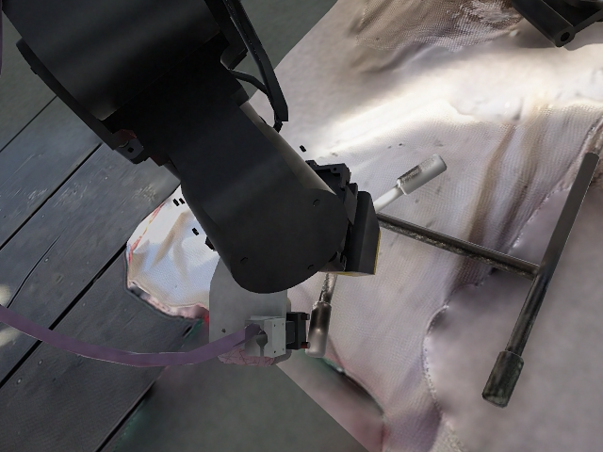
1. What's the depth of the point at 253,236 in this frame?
about 22.6 cm
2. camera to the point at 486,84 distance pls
about 52.0 cm
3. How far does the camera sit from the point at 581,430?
about 34.9 cm
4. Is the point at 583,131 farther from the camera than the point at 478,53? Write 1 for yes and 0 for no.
0
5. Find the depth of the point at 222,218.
about 21.2 cm
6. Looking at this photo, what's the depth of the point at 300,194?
about 22.4 cm
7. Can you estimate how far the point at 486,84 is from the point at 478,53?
about 3.8 cm
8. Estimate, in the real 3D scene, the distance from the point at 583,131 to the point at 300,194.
about 32.9 cm
